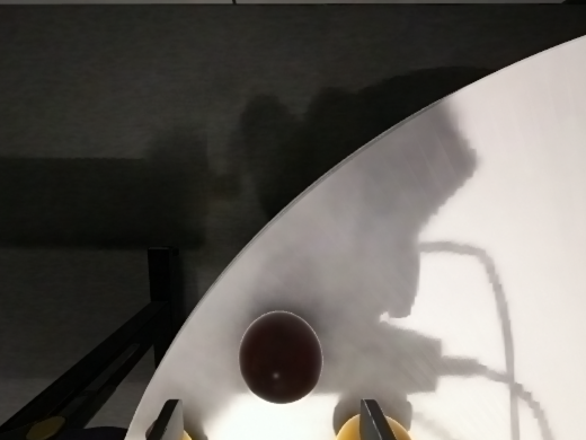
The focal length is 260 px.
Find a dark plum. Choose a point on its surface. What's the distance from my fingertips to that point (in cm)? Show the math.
Where the fingertips would meet: at (271, 396), depth ≈ 14.0 cm
Dark plum: at (286, 344), depth ≈ 14.5 cm
Forward = object depth - fingertip depth = 14.5 - 14.0 = 0.5 cm
Right of the fingertips ≈ 0.9 cm
Down from the fingertips ≈ -2.5 cm
Straight-line distance = √(forward² + right² + down²) = √(0.5² + 0.9² + (-2.5)²) = 2.7 cm
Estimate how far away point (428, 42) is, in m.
0.821
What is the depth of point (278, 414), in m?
0.203
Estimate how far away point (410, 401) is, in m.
0.199
